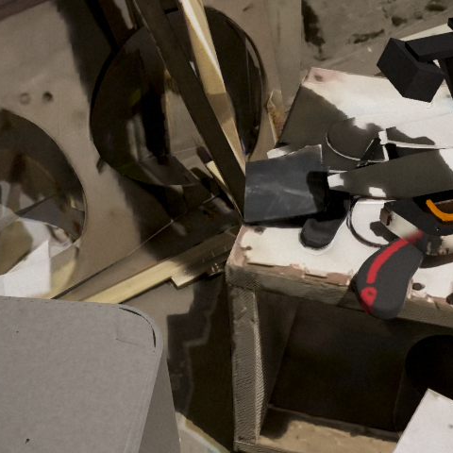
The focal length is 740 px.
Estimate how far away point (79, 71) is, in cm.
90.1
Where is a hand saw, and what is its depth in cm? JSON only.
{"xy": [384, 293], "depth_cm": 56.7}
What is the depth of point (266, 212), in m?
0.646
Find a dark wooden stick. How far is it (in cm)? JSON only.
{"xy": [209, 136], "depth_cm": 91.3}
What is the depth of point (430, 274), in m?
0.614
